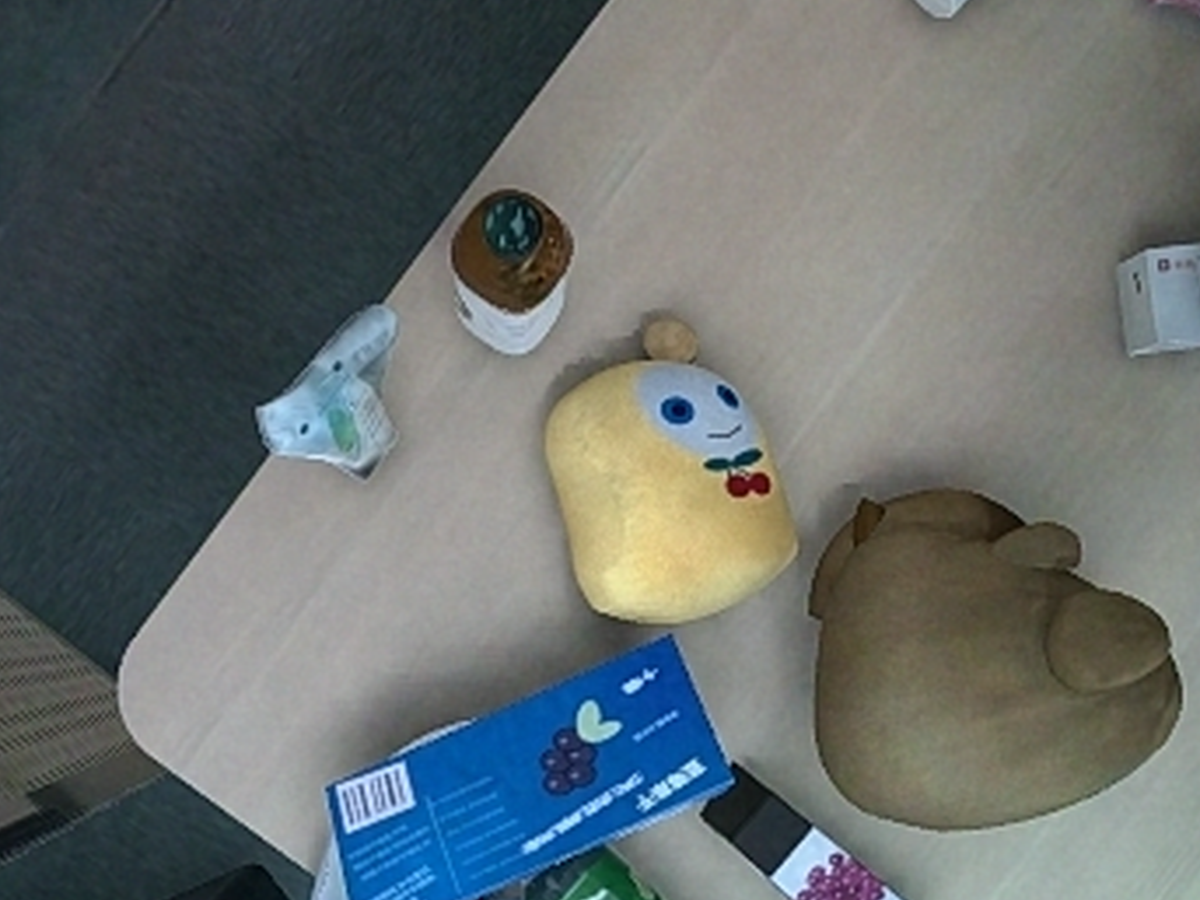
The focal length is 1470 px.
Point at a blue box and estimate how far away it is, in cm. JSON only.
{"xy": [414, 842], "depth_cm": 84.8}
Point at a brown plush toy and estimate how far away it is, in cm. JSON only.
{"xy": [960, 611], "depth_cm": 80.6}
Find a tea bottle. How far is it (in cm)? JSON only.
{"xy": [509, 302], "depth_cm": 78.6}
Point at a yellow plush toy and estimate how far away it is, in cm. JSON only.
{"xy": [690, 548], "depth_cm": 87.6}
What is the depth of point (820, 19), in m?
0.950
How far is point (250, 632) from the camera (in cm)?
93.4
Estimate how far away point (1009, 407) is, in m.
0.953
